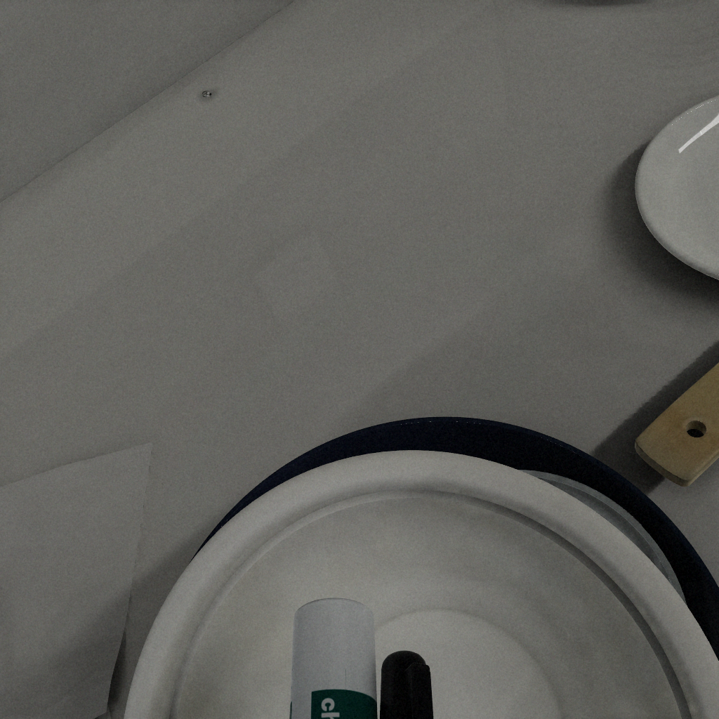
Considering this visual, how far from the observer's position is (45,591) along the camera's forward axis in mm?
353

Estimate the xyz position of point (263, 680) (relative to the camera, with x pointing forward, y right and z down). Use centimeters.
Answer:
(24.9, -3.0, 9.9)

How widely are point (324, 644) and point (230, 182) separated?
13.96 inches

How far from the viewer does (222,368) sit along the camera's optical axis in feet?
1.302

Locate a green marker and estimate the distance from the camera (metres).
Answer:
(340, 677), 0.155 metres

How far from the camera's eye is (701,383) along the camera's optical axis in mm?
303

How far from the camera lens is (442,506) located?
8.80 inches

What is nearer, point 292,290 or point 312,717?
point 312,717

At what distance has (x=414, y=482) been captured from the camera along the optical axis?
0.702 feet

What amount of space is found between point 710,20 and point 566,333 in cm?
21.8

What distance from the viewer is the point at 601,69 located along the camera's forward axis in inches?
17.49

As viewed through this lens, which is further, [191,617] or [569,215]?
[569,215]

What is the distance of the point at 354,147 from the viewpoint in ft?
1.507

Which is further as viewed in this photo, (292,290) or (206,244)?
(206,244)

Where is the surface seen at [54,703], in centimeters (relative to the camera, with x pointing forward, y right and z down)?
(32.0, -12.1, 13.6)

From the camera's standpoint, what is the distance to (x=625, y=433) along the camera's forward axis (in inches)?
12.90

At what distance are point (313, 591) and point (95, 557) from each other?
5.79 inches

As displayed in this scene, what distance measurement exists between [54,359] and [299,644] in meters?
0.309

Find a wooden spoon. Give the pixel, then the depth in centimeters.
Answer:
[676,462], 28.9 centimeters
